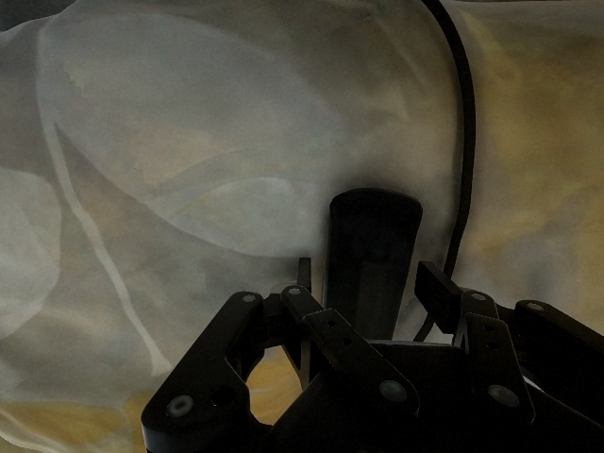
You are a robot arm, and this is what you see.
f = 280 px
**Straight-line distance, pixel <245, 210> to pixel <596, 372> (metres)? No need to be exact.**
Around 0.14 metres

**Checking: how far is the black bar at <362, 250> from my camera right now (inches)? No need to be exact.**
Around 6 inches

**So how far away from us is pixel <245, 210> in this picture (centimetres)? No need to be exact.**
Around 14 centimetres

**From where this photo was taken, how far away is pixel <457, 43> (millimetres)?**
Around 134 millimetres

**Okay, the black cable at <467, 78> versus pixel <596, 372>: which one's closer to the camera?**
Pixel <596, 372>

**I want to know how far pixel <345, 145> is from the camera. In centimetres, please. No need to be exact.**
Around 14 centimetres

